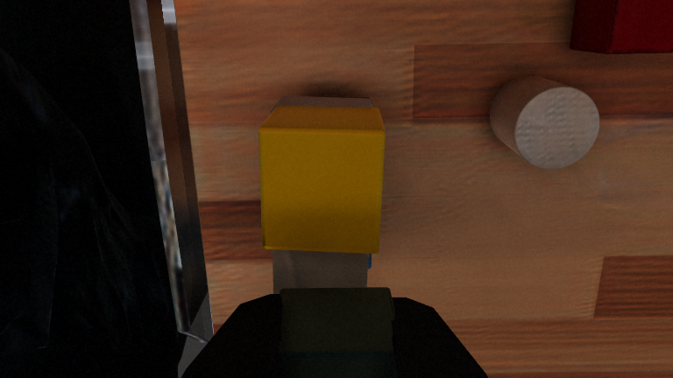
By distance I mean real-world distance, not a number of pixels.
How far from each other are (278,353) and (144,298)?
349 millimetres

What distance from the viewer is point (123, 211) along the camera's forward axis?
1.465 feet

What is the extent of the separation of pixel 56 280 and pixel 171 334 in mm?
151

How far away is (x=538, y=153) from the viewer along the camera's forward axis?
0.169 m

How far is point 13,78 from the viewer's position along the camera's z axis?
0.326 m

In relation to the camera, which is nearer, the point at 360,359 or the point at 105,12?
the point at 360,359

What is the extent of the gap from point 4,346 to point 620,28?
0.317m

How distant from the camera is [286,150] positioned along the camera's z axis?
0.367 feet

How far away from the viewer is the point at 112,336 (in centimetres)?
34.5

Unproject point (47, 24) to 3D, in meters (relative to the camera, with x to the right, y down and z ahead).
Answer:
(-0.234, -0.134, 0.406)

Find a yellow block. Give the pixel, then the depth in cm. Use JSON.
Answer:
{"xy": [301, 181], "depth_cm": 11.4}

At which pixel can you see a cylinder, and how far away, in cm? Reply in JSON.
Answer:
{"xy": [524, 119], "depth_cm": 16.5}

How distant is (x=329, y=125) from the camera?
0.113 meters

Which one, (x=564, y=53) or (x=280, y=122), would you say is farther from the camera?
(x=564, y=53)

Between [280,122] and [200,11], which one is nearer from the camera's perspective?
[280,122]

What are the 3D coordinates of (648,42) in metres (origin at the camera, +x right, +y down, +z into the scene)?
(0.099, -0.047, 0.158)

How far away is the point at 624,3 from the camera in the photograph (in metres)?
0.155

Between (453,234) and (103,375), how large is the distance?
26.2 centimetres

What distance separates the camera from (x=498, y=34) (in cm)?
18.6
